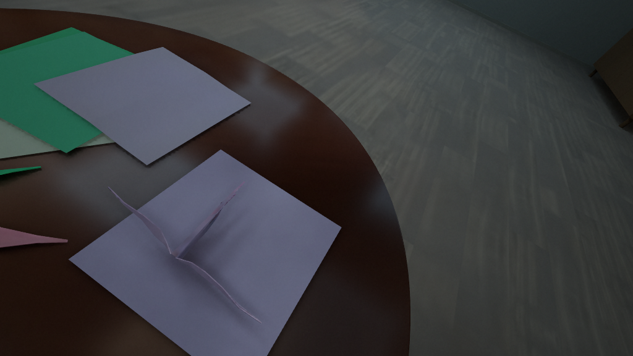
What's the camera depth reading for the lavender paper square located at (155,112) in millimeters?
284 mm
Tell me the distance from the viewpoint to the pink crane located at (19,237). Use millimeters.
182 mm
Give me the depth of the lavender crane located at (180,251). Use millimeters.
178 mm
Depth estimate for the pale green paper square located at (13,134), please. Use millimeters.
229 mm
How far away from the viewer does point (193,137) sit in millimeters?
284 mm
